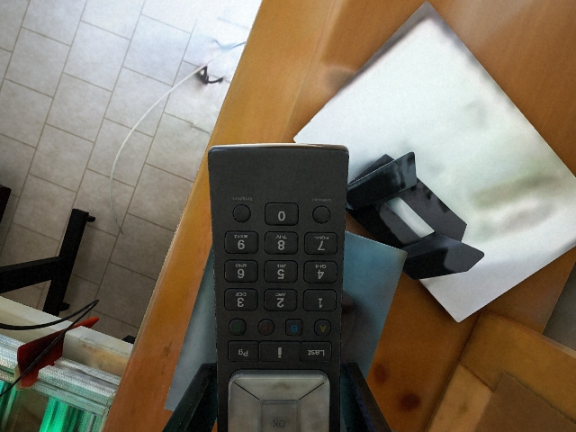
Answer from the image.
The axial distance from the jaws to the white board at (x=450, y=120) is 13.9 cm.
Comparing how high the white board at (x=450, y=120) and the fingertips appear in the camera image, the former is higher.
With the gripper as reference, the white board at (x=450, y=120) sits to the right.
